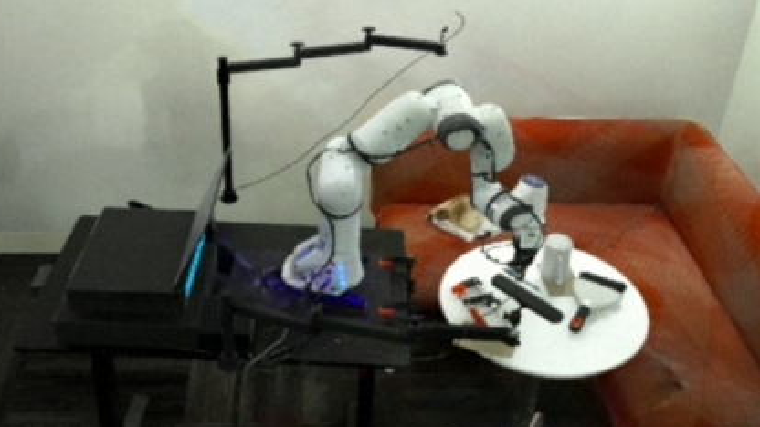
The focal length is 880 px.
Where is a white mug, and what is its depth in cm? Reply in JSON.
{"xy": [554, 260], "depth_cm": 264.3}
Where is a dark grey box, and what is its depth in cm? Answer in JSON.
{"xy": [110, 258], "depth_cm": 229.6}
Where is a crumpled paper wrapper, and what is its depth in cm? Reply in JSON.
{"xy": [472, 221], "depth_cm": 340.5}
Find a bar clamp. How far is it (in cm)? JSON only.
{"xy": [470, 302], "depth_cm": 257.2}
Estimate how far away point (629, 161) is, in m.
3.517
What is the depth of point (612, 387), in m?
2.728
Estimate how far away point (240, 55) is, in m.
3.481
